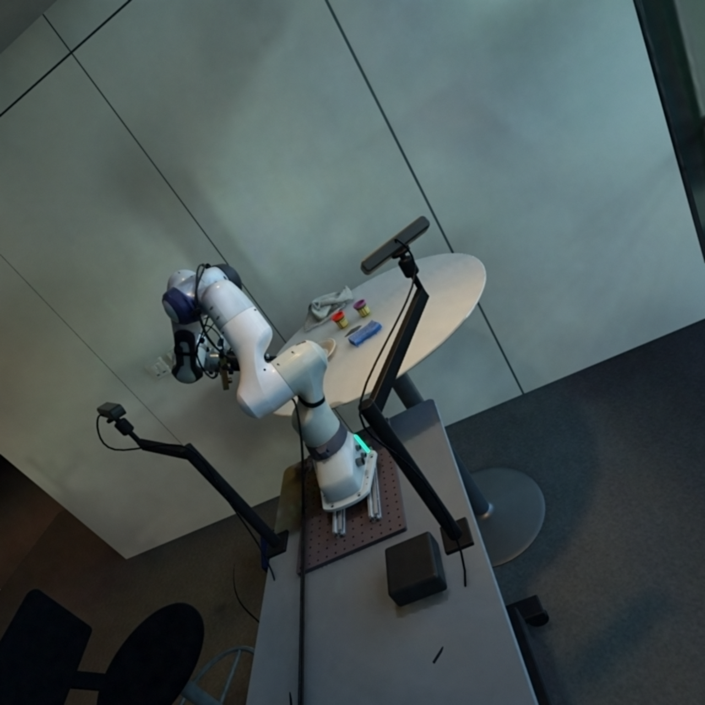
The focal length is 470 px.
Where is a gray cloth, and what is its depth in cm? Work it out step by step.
Pixel: (323, 307)
Edge pixels: (305, 320), (350, 290)
Apparent size = sqrt((350 - 305)^2 + (320 - 290)^2) = 54 px
Actual size ≈ 23.0 cm
Distance = focal length * actual size / apparent size = 470 * 23.0 / 54 = 200.2 cm
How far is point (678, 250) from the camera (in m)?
2.185
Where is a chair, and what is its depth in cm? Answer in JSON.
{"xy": [146, 678], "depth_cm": 147.5}
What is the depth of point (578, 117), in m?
1.936
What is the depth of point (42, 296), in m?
2.459
